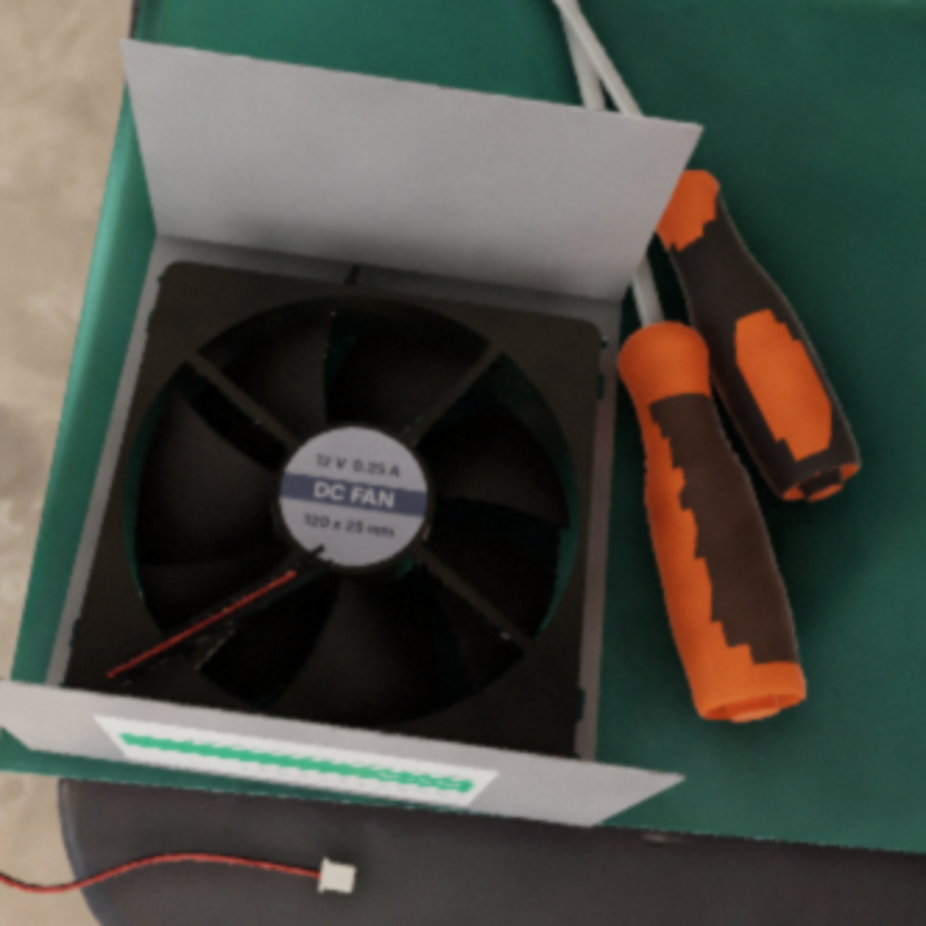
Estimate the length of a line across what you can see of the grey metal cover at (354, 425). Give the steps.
Real span ≈ 16.6 cm
Edge pixels: (303, 786), (404, 81)
Span in the image = √((404 - 303)² + (786 - 81)²) = 712 px
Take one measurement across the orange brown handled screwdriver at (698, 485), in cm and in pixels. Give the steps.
Real span ≈ 2.7 cm
Edge pixels: (644, 499), (747, 474)
Span in the image = √((747 - 644)² + (499 - 474)²) = 106 px
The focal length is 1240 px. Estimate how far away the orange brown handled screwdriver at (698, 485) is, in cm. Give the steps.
Distance = focal length × real span / span in the image = 1240 × 2.7 / 106 = 31.6 cm
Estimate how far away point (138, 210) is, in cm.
37.3
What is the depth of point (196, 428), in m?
0.32
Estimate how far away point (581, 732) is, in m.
0.32
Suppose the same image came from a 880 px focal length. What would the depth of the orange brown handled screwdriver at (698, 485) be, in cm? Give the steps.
Distance = focal length × real span / span in the image = 880 × 2.7 / 106 = 22.4 cm
